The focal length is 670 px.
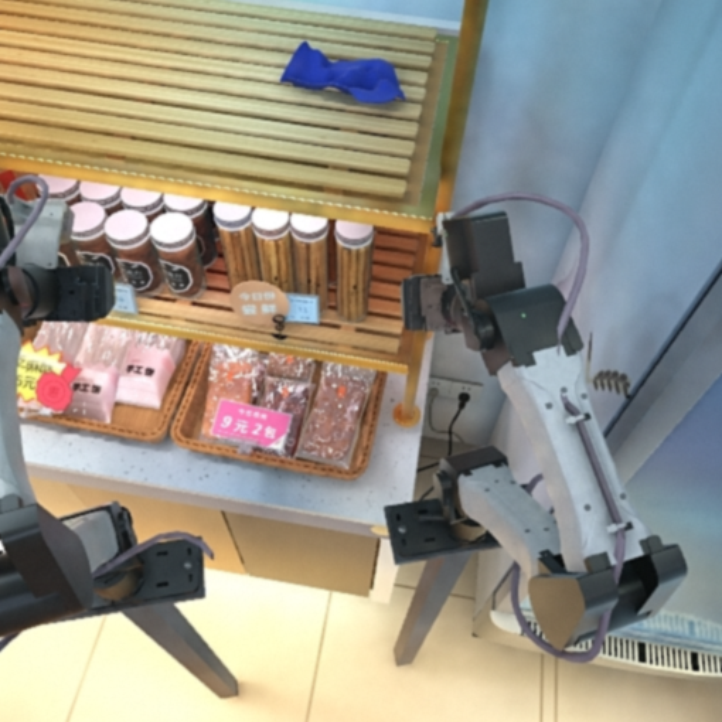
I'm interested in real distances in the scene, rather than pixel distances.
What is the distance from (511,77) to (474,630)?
138.1 cm

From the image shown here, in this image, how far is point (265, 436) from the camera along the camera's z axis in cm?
128.1

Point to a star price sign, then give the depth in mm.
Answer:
(44, 373), 1292 mm

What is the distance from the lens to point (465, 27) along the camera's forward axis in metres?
0.709

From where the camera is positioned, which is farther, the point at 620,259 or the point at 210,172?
the point at 620,259

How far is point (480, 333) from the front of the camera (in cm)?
57.9

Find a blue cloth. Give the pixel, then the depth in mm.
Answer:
(380,84), 888 mm

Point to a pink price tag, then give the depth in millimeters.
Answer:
(258,428), 1286 millimeters

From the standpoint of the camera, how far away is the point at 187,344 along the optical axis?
1516 millimetres

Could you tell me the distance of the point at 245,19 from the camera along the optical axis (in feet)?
3.298

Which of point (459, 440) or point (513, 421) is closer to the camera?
point (513, 421)

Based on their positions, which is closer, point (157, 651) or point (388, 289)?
point (388, 289)

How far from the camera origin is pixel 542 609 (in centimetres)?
59.4

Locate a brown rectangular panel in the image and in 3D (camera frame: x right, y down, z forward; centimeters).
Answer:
[341,564], at (-4.5, 47.8, 158.5)

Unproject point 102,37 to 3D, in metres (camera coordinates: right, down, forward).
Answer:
(-0.372, -0.465, 0.970)

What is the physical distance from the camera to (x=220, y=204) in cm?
97.4

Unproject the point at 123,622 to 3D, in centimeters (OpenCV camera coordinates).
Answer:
(-65.2, 71.8, 185.3)

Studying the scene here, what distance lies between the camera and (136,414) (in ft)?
4.647

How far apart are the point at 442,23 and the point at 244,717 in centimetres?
165.3

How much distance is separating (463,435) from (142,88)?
59.23 inches

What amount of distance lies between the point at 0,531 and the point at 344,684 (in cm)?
152.7
